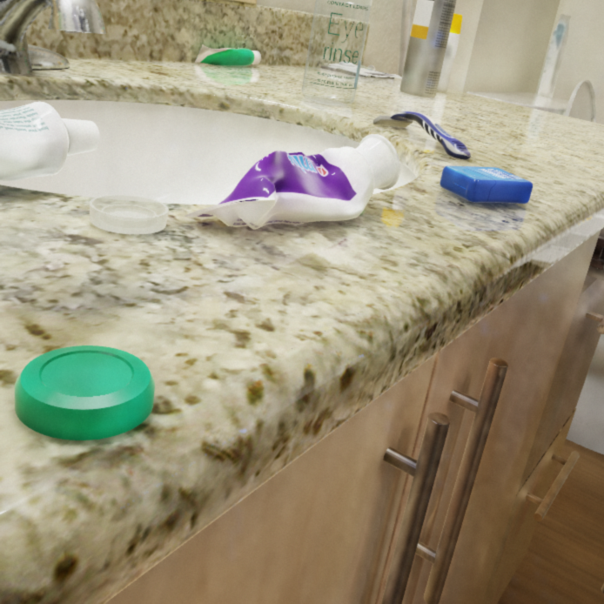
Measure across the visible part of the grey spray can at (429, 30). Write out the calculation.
Real span ≈ 5.2 cm
Edges: (411, 27), (449, 34)
Span in pixels = √((449 − 411)² + (34 − 27)²) = 39 px
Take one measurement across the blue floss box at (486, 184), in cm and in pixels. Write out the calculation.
Real span ≈ 5.9 cm
Edges: (439, 183), (532, 186)
Span in pixels = √((532 − 439)² + (186 − 183)²) = 93 px
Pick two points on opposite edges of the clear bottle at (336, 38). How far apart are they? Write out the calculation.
Real span ≈ 5.8 cm
Edges: (309, 34), (364, 44)
Span in pixels = √((364 − 309)² + (44 − 34)²) = 56 px
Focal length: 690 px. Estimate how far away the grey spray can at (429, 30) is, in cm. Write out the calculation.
Distance from the camera = focal length × real span ÷ span in pixels = 690 × 5.2 ÷ 39 = 92.0 cm
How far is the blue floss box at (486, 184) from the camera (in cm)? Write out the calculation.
Distance from the camera = focal length × real span ÷ span in pixels = 690 × 5.9 ÷ 93 = 43.8 cm
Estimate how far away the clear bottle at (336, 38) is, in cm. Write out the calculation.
Distance from the camera = focal length × real span ÷ span in pixels = 690 × 5.8 ÷ 56 = 71.5 cm
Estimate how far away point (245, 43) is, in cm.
95.7
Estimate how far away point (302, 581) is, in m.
0.352
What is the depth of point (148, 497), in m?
0.158
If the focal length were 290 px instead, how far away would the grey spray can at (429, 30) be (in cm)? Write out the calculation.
Distance from the camera = focal length × real span ÷ span in pixels = 290 × 5.2 ÷ 39 = 38.7 cm
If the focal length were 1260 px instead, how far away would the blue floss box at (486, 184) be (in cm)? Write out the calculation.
Distance from the camera = focal length × real span ÷ span in pixels = 1260 × 5.9 ÷ 93 = 79.9 cm
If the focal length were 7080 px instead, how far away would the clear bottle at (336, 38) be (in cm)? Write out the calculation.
Distance from the camera = focal length × real span ÷ span in pixels = 7080 × 5.8 ÷ 56 = 733.3 cm
